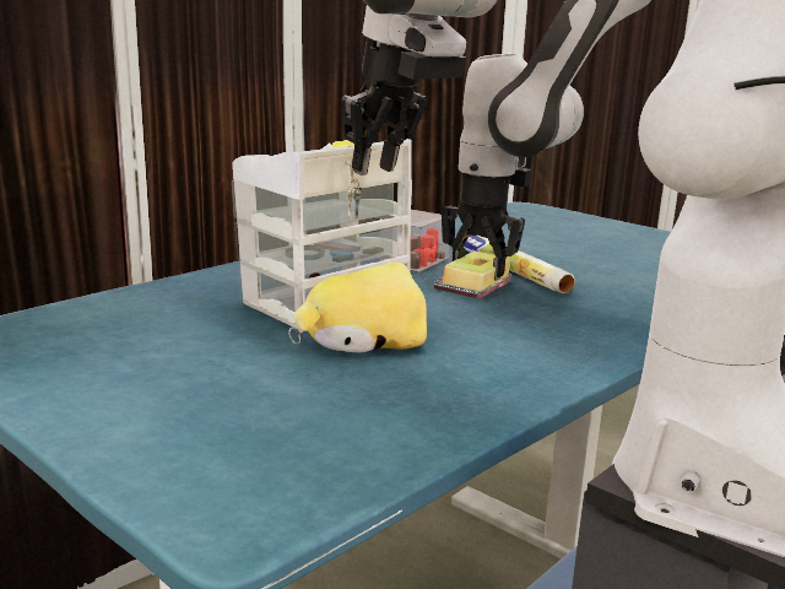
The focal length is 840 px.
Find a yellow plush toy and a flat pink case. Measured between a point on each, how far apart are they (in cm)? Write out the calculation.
Yellow plush toy: pixel (353, 302), depth ≈ 104.4 cm
Flat pink case: pixel (481, 295), depth ≈ 131.5 cm
Difference in the image plane ≈ 18.7 cm
Depth difference = 131.5 - 104.4 = 27.1 cm
Straight-line distance = sqrt(difference in the image plane^2 + depth difference^2) = sqrt(18.7^2 + 27.1^2) = 32.9 cm
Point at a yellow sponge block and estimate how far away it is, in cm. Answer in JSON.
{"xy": [463, 270], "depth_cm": 132.0}
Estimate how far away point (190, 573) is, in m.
0.654
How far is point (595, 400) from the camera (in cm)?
101.3
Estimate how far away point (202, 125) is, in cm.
168.6
